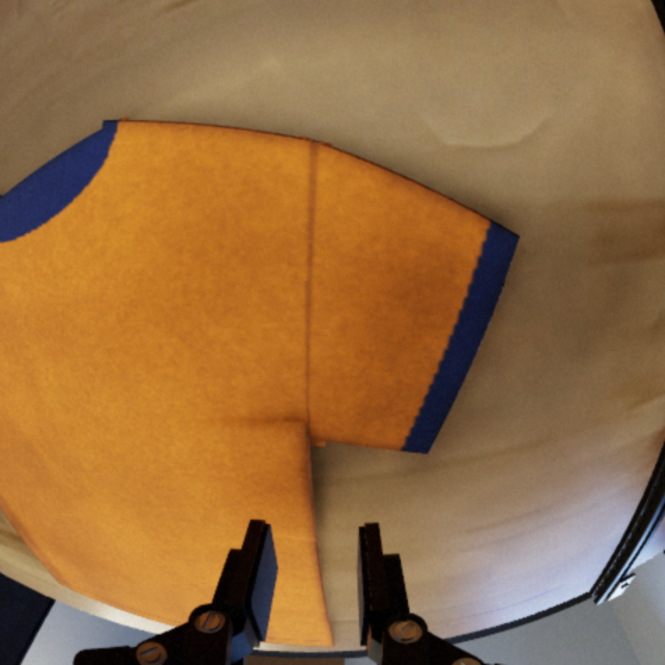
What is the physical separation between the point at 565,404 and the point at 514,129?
0.125 metres

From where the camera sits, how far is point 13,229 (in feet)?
0.372

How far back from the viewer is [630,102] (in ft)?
0.291

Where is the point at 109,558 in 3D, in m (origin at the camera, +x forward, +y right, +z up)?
(0.193, -0.178, -0.178)

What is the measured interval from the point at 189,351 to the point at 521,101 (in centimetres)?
16.3

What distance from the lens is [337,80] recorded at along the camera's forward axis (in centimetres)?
9.9

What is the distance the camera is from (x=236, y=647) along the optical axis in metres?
0.069

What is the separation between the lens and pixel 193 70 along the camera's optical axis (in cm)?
9.8

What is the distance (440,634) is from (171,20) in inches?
18.15

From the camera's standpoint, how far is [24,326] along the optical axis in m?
0.130

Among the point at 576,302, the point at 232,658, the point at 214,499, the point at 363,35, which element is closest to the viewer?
the point at 232,658

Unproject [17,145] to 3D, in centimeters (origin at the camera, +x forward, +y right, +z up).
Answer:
(10.4, -15.9, 9.3)

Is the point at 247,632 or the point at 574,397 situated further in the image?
the point at 574,397

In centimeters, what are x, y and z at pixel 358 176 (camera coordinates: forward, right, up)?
(10.6, 0.8, 5.2)

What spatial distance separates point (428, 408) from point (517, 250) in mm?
72

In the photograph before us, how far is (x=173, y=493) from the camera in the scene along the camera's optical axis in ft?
0.517

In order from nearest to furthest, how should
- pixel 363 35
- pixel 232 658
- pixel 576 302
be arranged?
pixel 232 658 < pixel 363 35 < pixel 576 302

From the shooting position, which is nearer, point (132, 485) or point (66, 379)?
point (66, 379)

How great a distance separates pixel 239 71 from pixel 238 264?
0.074 m

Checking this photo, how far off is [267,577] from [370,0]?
0.700 ft

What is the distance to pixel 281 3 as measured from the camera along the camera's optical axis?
0.088 meters

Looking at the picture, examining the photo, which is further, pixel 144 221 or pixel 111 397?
pixel 111 397

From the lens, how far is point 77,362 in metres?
0.134
